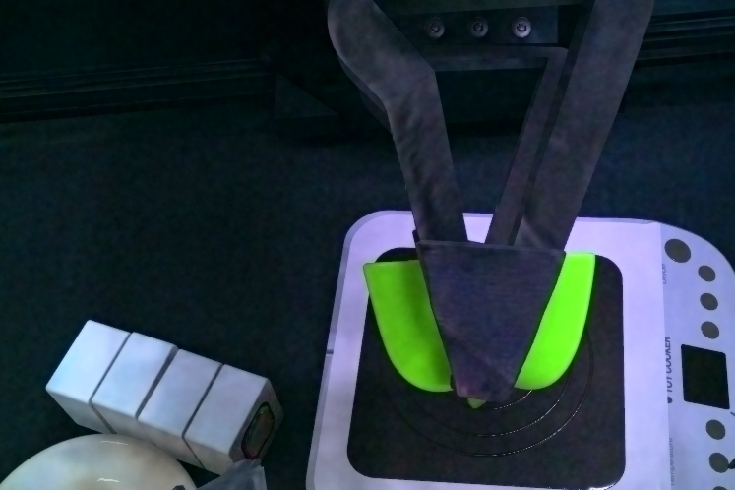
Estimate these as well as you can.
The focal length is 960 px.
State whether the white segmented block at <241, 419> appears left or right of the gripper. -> Left.
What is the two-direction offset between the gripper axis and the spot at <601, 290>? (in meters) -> Right 0.069 meters and down 0.103 meters.
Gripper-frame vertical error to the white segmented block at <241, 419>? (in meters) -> Down 0.138 meters.
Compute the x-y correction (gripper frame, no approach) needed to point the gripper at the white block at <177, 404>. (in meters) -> Left 0.113 meters and down 0.135 meters.
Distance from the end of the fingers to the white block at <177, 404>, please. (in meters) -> 0.282 meters.
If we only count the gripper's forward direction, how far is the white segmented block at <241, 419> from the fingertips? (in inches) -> 8.4 inches.
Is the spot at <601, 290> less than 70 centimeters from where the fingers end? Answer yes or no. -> Yes.
